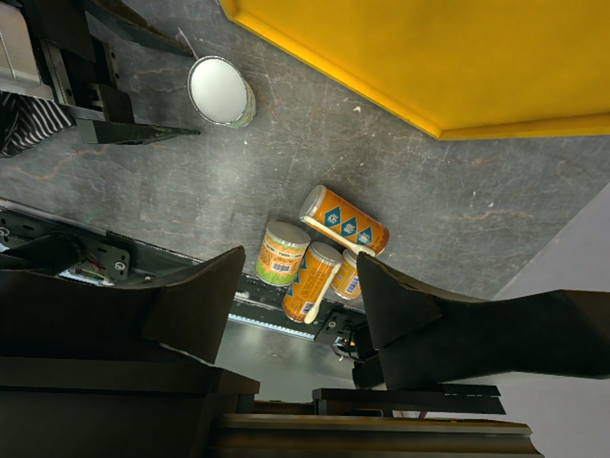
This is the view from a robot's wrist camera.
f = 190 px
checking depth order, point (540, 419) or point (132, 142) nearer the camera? Point (132, 142).
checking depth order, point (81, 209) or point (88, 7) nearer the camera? Point (88, 7).
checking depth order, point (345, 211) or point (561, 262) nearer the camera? Point (345, 211).
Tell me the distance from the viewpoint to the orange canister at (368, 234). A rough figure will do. 0.31m.
